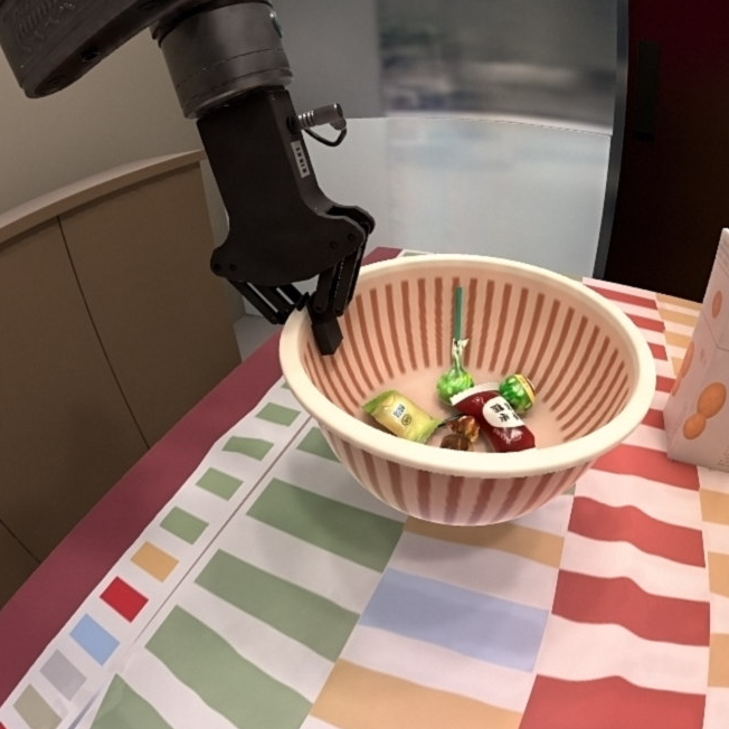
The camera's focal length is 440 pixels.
1. At what distance from the camera does the dark red candy packet at (481, 406) appear? Use a full sentence.
From the viewpoint of this photo, the dark red candy packet at (481, 406) is 256mm away.
2. At what distance from the camera does the small lime candy packet at (419, 422) appear? Use a full sentence.
From the viewpoint of this photo, the small lime candy packet at (419, 422) is 263mm away.
3. At what distance from the camera does the green lollipop at (446, 388) appear? Use a full sentence.
From the viewpoint of this photo, the green lollipop at (446, 388) is 274mm away.
